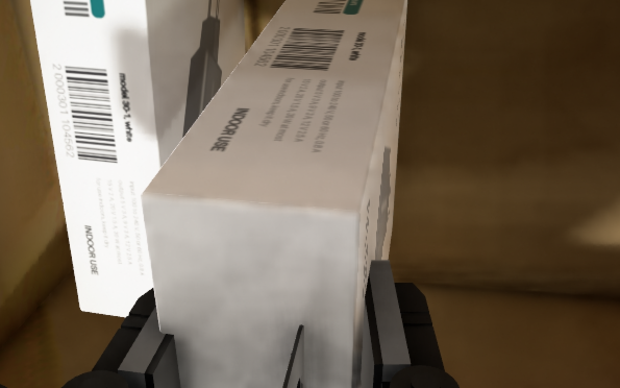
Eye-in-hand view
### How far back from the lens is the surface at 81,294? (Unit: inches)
10.3 inches

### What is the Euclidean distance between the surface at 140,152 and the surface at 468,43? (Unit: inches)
5.6 inches

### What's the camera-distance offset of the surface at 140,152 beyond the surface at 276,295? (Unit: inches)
4.0 inches

